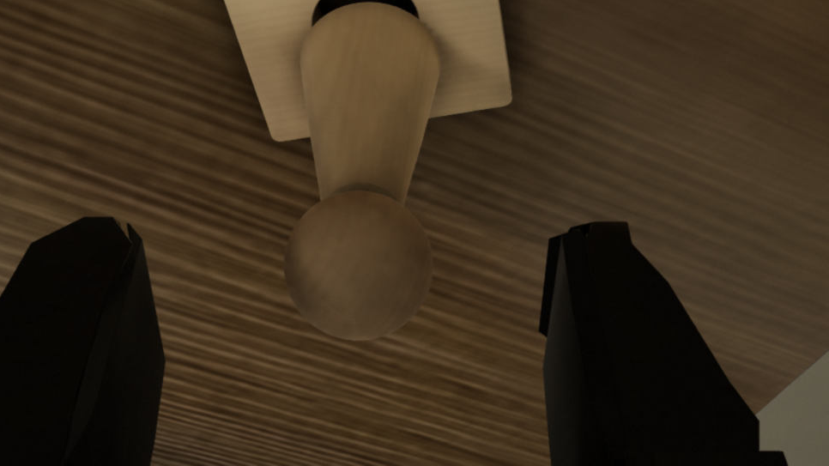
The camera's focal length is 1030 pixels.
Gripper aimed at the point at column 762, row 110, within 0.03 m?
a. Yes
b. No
b. No
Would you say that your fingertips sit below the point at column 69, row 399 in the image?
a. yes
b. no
b. no
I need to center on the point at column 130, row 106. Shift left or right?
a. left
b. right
a. left
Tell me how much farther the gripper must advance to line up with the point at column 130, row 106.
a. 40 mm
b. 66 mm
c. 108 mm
b. 66 mm
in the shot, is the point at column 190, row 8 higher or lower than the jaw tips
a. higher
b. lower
a. higher
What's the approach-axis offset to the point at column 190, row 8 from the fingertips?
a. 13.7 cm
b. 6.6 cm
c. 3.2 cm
b. 6.6 cm
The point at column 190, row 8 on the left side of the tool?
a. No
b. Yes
b. Yes
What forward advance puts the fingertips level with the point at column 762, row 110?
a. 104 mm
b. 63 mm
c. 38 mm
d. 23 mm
b. 63 mm
